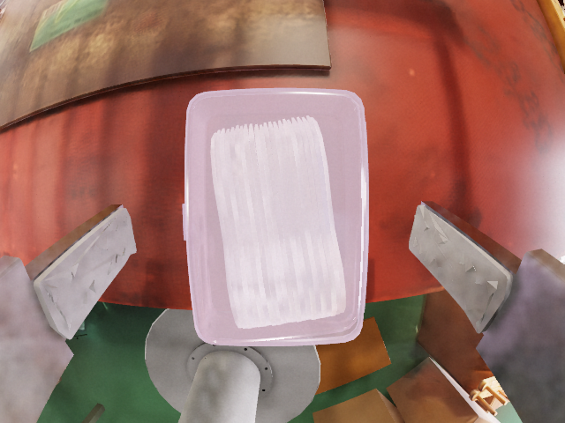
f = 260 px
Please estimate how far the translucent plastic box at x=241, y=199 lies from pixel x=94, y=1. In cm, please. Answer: 16.2 cm
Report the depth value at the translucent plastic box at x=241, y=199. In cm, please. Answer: 7.7 cm
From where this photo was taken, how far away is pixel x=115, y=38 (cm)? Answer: 9.3 cm
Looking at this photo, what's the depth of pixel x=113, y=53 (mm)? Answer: 93 mm
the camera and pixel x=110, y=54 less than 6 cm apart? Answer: no
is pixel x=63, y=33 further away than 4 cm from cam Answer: yes
